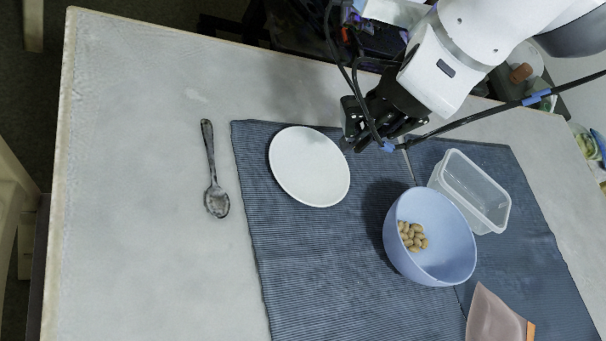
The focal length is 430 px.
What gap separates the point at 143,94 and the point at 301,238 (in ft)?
0.960

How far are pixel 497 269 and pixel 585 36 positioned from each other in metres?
0.459

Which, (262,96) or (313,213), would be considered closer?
(313,213)

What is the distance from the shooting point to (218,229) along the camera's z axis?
1.806 ft

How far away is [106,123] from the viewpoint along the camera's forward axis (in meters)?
0.548

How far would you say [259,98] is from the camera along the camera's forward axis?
2.275 ft

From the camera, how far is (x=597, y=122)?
1909 millimetres

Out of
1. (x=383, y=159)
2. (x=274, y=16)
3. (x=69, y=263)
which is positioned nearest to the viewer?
(x=69, y=263)

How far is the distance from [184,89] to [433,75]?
374mm

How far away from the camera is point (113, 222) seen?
494mm

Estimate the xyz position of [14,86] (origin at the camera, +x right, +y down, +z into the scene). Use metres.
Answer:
(-0.857, -0.250, 1.295)

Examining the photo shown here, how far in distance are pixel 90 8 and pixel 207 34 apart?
41.8cm

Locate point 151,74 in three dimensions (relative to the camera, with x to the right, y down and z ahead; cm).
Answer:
(-21.5, -13.6, 61.7)

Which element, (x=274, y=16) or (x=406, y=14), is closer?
(x=406, y=14)

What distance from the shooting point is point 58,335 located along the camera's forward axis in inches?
16.47

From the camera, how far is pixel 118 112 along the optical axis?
0.564 metres

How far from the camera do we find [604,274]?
0.920 metres
